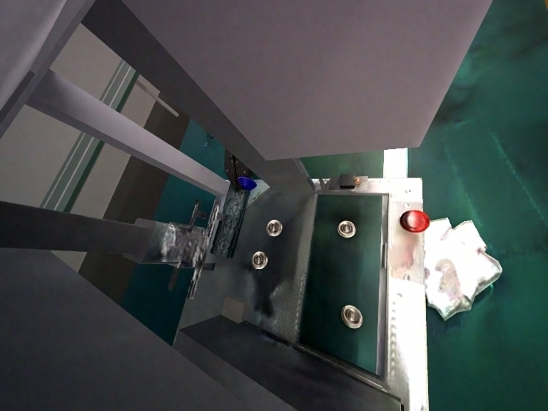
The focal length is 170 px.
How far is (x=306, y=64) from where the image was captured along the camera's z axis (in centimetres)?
7.6

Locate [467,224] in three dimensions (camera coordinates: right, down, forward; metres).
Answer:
(0.300, 0.029, 0.257)

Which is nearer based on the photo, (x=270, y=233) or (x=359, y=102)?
(x=359, y=102)

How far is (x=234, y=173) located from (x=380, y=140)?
12.16 inches

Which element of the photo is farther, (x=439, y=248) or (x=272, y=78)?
(x=439, y=248)

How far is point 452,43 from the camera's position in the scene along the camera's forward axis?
2.36 inches

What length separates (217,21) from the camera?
2.63 inches

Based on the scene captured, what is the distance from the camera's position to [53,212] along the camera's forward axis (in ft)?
0.603

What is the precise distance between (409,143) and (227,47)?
0.120 meters

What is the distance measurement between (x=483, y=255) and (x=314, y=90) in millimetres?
345

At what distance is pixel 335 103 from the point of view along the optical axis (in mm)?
92

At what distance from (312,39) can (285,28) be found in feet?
0.037

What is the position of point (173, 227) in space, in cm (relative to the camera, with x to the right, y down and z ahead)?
(-17.5, 3.9, 28.7)

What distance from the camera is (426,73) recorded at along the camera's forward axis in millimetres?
70

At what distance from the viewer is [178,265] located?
301mm

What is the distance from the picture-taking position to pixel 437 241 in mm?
265

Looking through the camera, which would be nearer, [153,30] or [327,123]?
[153,30]
